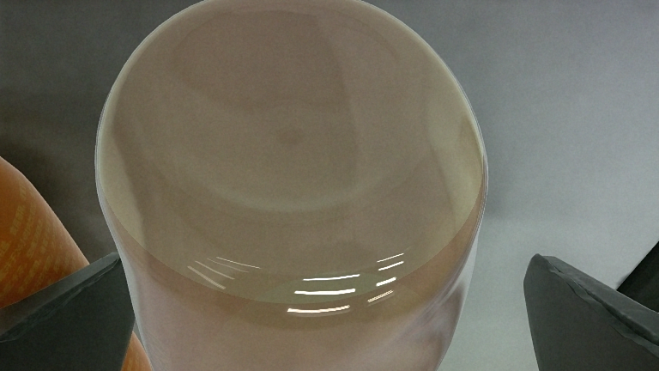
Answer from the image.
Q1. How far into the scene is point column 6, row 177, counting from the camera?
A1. about 13.4 centimetres

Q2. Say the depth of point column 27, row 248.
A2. about 12.9 centimetres

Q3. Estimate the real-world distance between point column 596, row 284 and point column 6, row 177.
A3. about 11.4 centimetres

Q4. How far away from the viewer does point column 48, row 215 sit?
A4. about 14.2 centimetres

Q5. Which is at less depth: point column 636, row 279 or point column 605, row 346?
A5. point column 605, row 346

